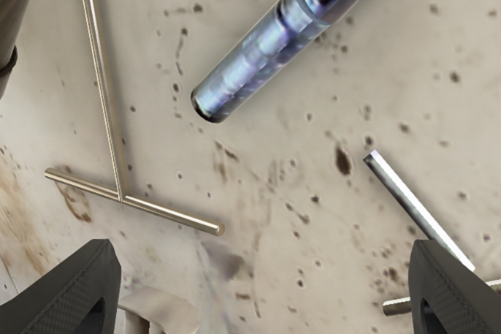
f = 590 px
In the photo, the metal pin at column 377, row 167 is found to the right of the gripper.
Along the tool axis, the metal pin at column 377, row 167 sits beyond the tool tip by 0.150 m.
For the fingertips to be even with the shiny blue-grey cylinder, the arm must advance 0.170 m.
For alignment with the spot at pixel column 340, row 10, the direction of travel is right.
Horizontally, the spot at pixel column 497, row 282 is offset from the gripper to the right.
